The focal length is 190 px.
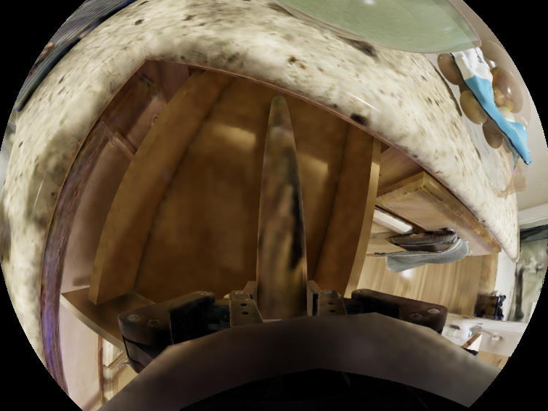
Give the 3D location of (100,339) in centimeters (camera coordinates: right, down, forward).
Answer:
(-32.8, 25.2, 19.2)

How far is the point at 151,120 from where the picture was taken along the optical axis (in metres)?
0.236

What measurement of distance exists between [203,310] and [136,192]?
147mm

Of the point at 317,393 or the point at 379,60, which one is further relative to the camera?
the point at 379,60

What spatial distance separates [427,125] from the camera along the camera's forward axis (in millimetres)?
138

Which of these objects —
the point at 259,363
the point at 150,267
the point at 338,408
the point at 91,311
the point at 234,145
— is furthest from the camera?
the point at 234,145

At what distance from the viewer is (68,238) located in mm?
119

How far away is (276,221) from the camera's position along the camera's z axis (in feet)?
0.495

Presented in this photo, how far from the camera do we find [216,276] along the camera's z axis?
0.229m

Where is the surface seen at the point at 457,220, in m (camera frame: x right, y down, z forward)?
(0.341, 0.027, 0.242)

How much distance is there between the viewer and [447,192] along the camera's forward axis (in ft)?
0.706

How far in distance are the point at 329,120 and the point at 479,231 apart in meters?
0.402

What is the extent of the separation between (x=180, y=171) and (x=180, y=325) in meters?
0.222

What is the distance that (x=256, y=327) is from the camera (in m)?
0.021

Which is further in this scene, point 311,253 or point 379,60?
point 311,253

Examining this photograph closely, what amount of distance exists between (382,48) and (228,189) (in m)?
0.288

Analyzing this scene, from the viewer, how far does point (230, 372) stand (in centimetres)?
1.2
